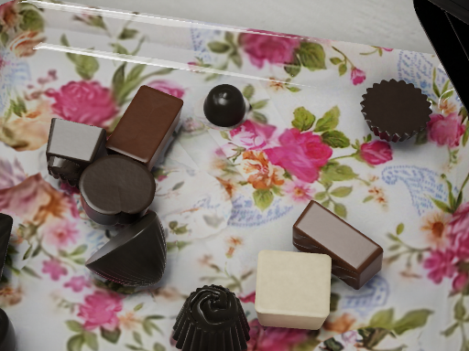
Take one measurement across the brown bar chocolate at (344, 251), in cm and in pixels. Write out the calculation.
Actual span ≈ 3.7 cm
Opposite edges: (297, 218), (376, 274)
Apparent span = √((376 - 297)² + (274 - 218)²) = 97 px
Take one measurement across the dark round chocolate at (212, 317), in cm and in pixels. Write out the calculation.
Actual span ≈ 2.6 cm
Opposite edges: (175, 317), (246, 317)
Apparent span = 246 - 175 = 71 px
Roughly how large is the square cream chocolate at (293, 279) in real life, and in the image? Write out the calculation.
Actual span ≈ 2.8 cm
Opposite edges: (290, 328), (295, 252)
Apparent span = √((295 - 290)² + (328 - 252)²) = 76 px
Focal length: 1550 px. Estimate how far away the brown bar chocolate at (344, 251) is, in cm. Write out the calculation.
Depth = focal length · actual span / apparent span = 1550 · 3.7 / 97 = 59.1 cm
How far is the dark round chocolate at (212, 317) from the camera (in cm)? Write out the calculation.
Depth = focal length · actual span / apparent span = 1550 · 2.6 / 71 = 56.8 cm
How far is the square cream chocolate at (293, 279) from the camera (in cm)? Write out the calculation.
Depth = focal length · actual span / apparent span = 1550 · 2.8 / 76 = 57.1 cm
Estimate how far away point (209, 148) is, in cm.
62.4
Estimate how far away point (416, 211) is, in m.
0.614
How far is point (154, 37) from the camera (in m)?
0.646
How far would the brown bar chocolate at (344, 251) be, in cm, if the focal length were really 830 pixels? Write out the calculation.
Depth = focal length · actual span / apparent span = 830 · 3.7 / 97 = 31.7 cm
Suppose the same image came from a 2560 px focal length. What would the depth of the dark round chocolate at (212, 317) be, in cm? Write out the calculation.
Depth = focal length · actual span / apparent span = 2560 · 2.6 / 71 = 93.7 cm
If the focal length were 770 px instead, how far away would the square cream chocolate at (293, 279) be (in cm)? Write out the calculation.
Depth = focal length · actual span / apparent span = 770 · 2.8 / 76 = 28.4 cm
